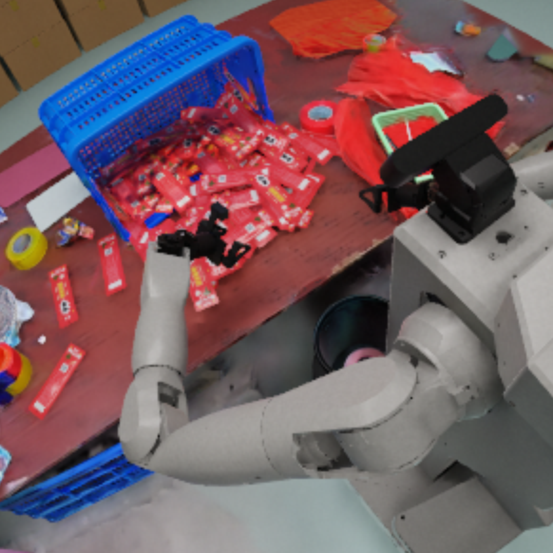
Question: What's the difference between how far the surface at (396, 78) is and how far the tipped blue crate at pixel (168, 65) is from the camera? Roughly is fine. Answer in a sentence.
Answer: How much farther the surface at (396, 78) is than the tipped blue crate at pixel (168, 65) from the camera: 0.4 meters.

Question: What's the length of the vector from the red packet at pixel (261, 179) to the tipped blue crate at pixel (168, 65)? Roughly is fine. Answer in a sentence.
Answer: The tipped blue crate at pixel (168, 65) lies at a distance from the red packet at pixel (261, 179) of about 0.4 meters.

Question: distance from camera to the red packet at pixel (261, 179)? Roughly is fine. Answer in a sentence.
Answer: The camera sees the red packet at pixel (261, 179) at a depth of 1.5 meters.

Question: What's the camera's distance to the surface at (460, 257)? Roughly is fine. Answer in a sentence.
Answer: From where the picture was taken, the surface at (460, 257) is about 0.5 meters away.

Question: Find the depth of the surface at (141, 190). Roughly is fine. Answer in a sentence.
Answer: The camera is separated from the surface at (141, 190) by 1.6 meters.

Question: ok so the surface at (409, 350) and the surface at (242, 147), which one is further away from the camera in this shot
Answer in a sentence.
Answer: As for the surface at (409, 350) and the surface at (242, 147), the farther away is the surface at (242, 147).

Question: please estimate depth for the surface at (405, 344)
Roughly is fine. Answer in a sentence.
Answer: The camera sees the surface at (405, 344) at a depth of 0.6 meters.

